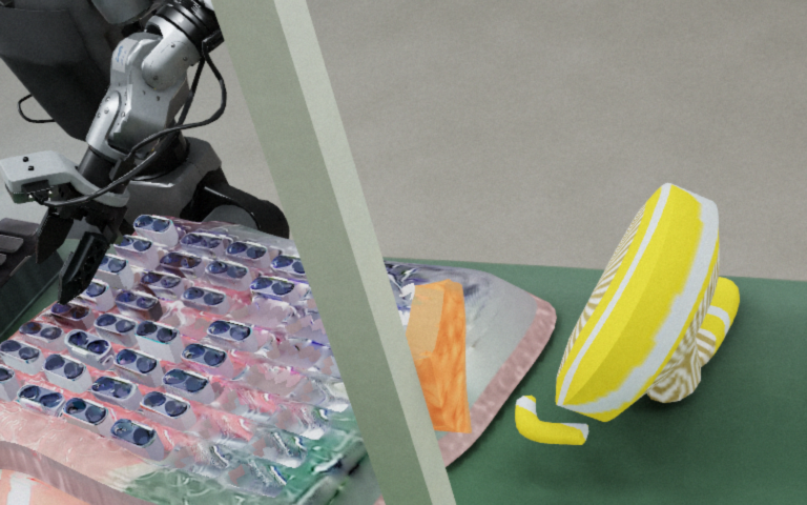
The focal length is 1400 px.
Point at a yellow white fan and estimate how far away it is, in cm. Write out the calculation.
Position in the image: (653, 330)
Endpoints: (601, 420), (716, 207)
Size in pixels = √((716 - 601)² + (420 - 207)²) = 242 px
Actual size ≈ 20.3 cm
Depth = focal length · actual size / size in pixels = 1400 · 20.3 / 242 = 117.4 cm
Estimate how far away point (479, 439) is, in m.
1.31
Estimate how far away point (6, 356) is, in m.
1.46
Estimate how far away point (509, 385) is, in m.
1.34
